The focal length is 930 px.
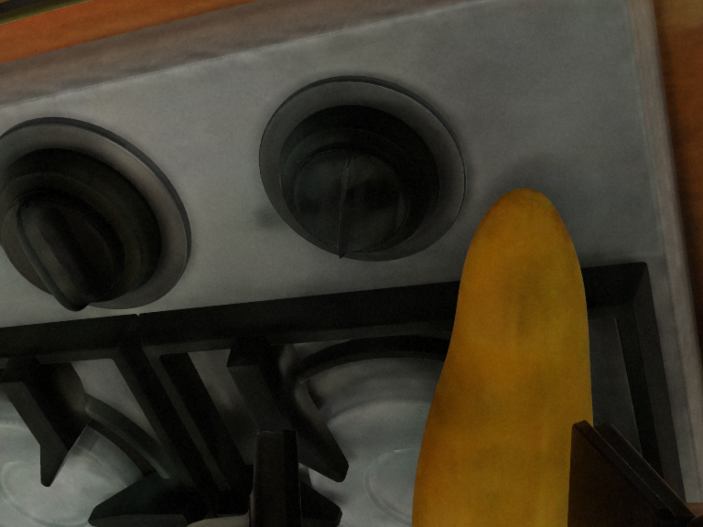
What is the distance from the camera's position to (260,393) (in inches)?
9.76

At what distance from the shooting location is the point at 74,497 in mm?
324

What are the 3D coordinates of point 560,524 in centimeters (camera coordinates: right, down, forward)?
(4.6, 5.8, 20.8)

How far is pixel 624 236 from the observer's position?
0.708 ft

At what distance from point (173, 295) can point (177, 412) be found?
4.4 centimetres

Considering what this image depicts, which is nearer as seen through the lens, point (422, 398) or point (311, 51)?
point (311, 51)

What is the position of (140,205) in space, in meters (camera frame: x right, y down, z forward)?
(-0.054, -0.015, 0.235)

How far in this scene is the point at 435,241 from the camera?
0.741 ft

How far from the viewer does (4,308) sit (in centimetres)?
28.1

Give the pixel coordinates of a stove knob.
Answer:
(351, 198)

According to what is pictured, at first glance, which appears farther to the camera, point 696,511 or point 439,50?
point 439,50

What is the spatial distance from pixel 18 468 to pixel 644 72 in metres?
0.24

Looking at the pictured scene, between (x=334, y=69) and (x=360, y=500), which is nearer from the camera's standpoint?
(x=334, y=69)

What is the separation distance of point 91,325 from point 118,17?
93 millimetres

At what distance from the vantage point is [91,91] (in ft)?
0.74

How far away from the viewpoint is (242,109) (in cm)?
21.8

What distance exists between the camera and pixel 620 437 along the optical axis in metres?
0.16
